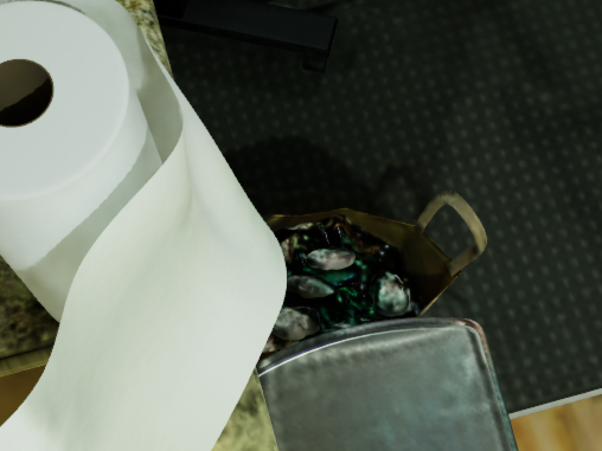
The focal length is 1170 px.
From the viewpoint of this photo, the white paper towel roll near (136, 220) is 0.66 m away.
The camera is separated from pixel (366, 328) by 1.21 m.
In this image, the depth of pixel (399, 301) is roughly 1.65 m.
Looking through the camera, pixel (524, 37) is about 2.07 m away.
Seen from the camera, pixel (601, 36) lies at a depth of 2.06 m.
